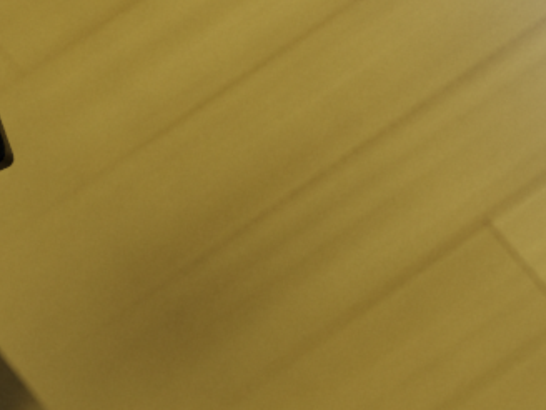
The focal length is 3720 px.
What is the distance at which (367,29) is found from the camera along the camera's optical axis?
162.5 centimetres

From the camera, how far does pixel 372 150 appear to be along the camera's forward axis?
1601mm

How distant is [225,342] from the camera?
1559 mm

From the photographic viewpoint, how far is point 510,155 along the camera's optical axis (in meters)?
1.604

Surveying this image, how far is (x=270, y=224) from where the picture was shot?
1.583 metres

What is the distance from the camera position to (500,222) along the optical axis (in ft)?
5.219

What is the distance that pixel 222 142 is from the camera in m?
1.598

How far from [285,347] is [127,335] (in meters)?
0.066

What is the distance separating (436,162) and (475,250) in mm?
44

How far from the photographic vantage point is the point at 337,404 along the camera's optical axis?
5.088 feet

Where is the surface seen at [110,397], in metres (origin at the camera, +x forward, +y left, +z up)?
(1.546, 0.067, -0.080)

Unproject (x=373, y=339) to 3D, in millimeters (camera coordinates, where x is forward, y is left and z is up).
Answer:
(1564, -42, -56)

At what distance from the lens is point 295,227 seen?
1584 millimetres

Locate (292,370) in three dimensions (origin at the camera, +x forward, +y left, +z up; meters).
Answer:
(1.556, -0.008, -0.069)
